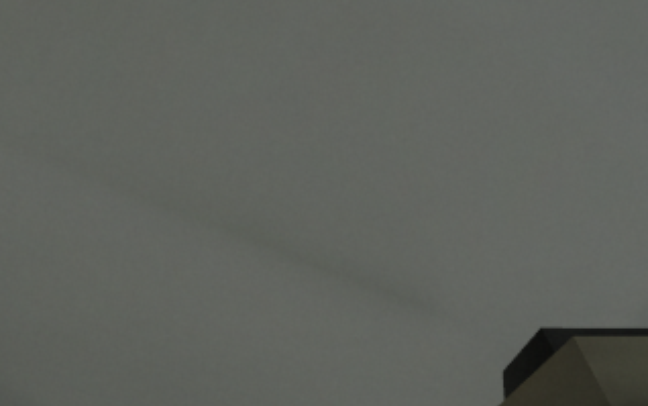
Operator: Give me the depth of point <37, 272>. A rough figure will do. Tell me briefly.
Robot: 0.20 m or so.
Operator: Measure the straight-line distance from point <528, 270> to point <153, 7>. A rough figure will do. Tell me briefly.
Robot: Somewhere around 0.06 m.
Operator: In this picture, how far from the camera is point <528, 270>? A rough figure will do. Answer in a sentence.
Robot: The camera is 0.22 m from point <528, 270>.
Operator: Camera distance of point <530, 135>? A rough figure will do. Answer in a sentence.
Robot: The depth is 0.22 m.
Operator: Find the distance between point <591, 74> and the camera. A rough figure will do. Answer in a sentence.
Robot: The camera is 0.23 m from point <591, 74>.
Operator: Not the pixel distance, the real one: how far is point <58, 239> from point <382, 135>? A rough figure will do. Answer in a sentence.
Robot: That's roughly 0.04 m.
Operator: Compute the norm of the vector from point <530, 135> to point <37, 272>. A rough figure will do. Tell me briefly.
Robot: About 0.06 m apart.
